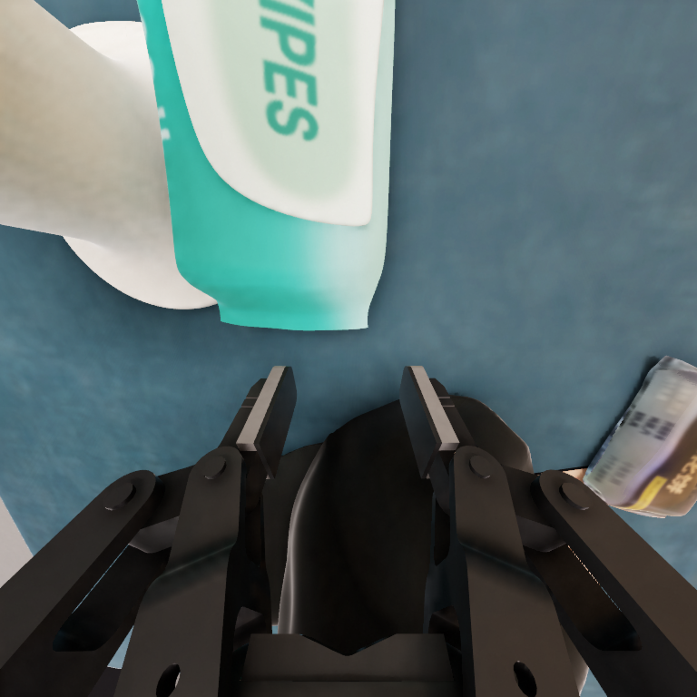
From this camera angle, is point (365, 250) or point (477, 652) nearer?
point (477, 652)

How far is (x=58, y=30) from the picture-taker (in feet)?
0.212

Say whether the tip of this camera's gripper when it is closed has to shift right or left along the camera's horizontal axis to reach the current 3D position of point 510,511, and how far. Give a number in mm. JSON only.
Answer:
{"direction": "right", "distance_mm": 35}

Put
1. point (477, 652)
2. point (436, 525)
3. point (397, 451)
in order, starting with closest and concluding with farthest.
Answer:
point (477, 652), point (436, 525), point (397, 451)

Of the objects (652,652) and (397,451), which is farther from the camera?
(397,451)

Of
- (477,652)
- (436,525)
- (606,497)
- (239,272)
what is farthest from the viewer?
(606,497)

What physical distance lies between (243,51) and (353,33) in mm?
37

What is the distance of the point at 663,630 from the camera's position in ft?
0.107

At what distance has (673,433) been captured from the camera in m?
0.133

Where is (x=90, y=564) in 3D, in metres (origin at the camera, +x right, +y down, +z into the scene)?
(-0.048, 0.040, 0.038)

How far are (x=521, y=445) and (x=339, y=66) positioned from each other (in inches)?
7.96

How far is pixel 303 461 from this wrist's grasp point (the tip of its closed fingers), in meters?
0.112

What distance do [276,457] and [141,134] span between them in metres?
0.135

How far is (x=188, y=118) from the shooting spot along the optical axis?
6.8cm

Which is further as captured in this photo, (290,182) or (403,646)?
(290,182)

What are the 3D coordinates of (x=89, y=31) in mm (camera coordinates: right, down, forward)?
(-129, -157, 103)

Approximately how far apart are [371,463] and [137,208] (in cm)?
16.8

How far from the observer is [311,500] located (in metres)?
0.113

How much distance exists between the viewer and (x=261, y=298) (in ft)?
0.308

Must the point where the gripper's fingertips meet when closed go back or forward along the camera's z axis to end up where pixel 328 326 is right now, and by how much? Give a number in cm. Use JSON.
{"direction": "forward", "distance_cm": 2.0}

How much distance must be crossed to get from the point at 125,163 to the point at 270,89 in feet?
0.202

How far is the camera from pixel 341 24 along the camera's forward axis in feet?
0.225

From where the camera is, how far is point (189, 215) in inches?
2.97

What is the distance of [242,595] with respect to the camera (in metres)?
0.038

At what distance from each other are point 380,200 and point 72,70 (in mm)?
107

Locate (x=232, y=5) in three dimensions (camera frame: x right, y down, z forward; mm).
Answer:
(-35, -102, 62)

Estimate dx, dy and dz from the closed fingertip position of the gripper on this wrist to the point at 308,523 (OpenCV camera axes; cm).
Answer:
(-2.0, 6.9, 0.9)
